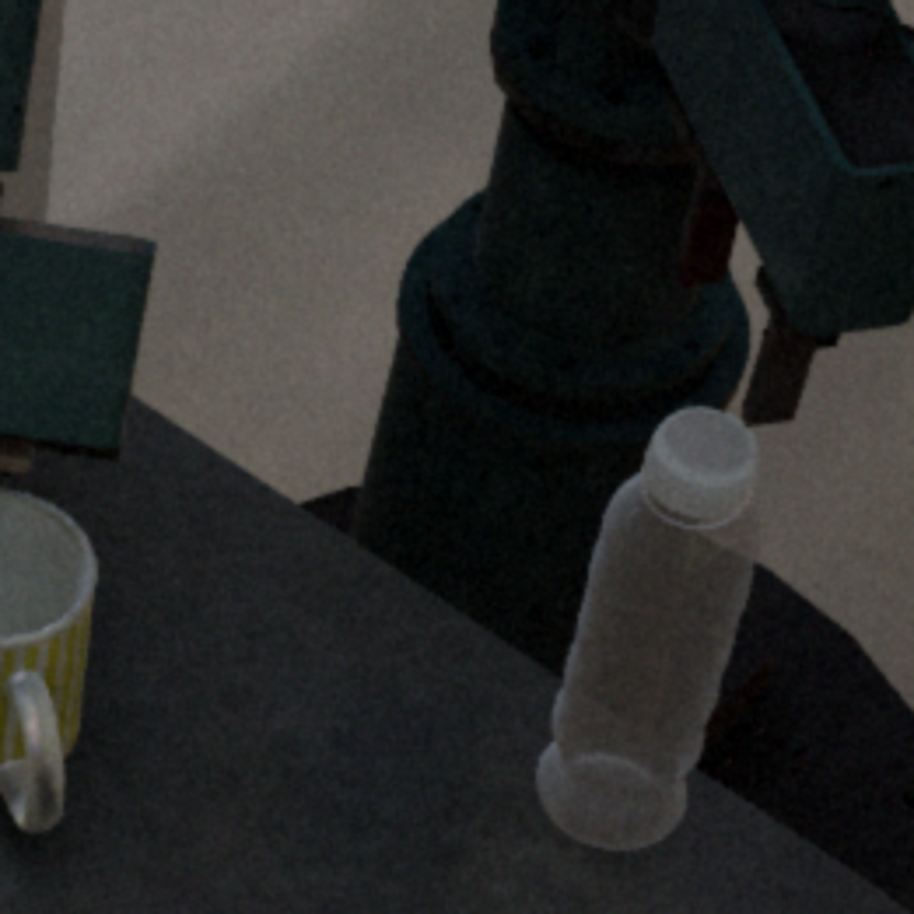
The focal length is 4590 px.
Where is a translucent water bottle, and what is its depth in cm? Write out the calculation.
Pixel: (625, 768)
Endpoints: (570, 647), (720, 687)
Span in the image = sqrt((720 - 570)^2 + (687 - 647)^2) = 155 px
True span: about 5.8 cm
Depth = focal length * true span / span in the image = 4590 * 5.8 / 155 = 171.8 cm
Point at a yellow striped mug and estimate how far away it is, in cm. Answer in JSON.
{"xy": [5, 691], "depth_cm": 171.0}
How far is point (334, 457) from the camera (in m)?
2.93
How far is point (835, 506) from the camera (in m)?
2.94
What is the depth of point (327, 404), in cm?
296.3
